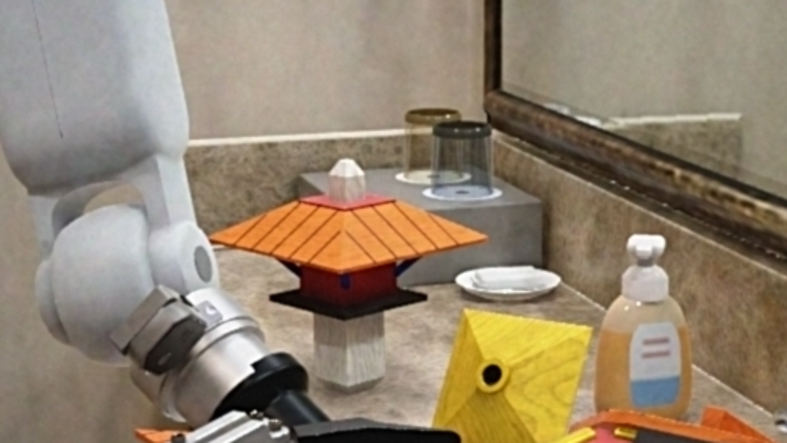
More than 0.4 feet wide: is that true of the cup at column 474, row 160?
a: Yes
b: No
b

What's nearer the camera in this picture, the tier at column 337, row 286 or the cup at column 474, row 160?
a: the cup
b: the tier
b

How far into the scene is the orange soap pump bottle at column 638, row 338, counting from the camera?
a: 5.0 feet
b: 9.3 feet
a

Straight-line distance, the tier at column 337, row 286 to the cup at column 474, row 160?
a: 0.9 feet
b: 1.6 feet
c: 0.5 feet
b

